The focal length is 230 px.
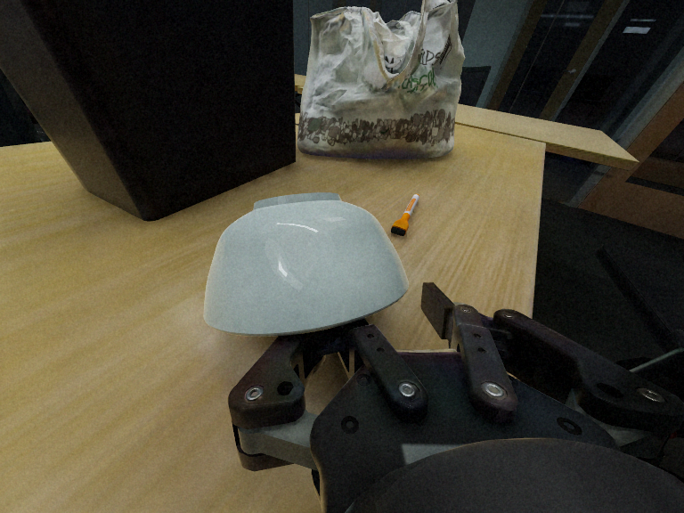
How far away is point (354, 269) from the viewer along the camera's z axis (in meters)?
0.106

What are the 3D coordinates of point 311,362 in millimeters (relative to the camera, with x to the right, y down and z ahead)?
(-15, 54, 116)

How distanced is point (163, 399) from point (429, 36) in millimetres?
573

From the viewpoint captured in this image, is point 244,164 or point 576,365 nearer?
point 576,365

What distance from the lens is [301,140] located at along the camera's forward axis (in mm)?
473

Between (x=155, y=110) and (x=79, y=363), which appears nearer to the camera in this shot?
(x=79, y=363)

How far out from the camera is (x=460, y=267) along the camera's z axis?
0.254 meters

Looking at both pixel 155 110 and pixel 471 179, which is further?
pixel 471 179

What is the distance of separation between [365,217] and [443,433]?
0.095m

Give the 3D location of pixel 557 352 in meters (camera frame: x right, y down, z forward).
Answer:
(0.085, 0.038, 0.091)

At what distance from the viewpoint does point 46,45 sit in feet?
0.539

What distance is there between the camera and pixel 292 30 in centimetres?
33.0

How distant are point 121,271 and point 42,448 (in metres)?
0.131

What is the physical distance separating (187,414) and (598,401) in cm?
18.3

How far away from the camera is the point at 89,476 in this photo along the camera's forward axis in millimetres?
110

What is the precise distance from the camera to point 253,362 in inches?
6.16

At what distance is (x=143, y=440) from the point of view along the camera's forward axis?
12.1cm

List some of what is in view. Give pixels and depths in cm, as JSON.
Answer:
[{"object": "white cloth tote bag", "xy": [394, 93], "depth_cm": 39.7}, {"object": "bowl", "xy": [349, 253], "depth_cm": 10.7}]
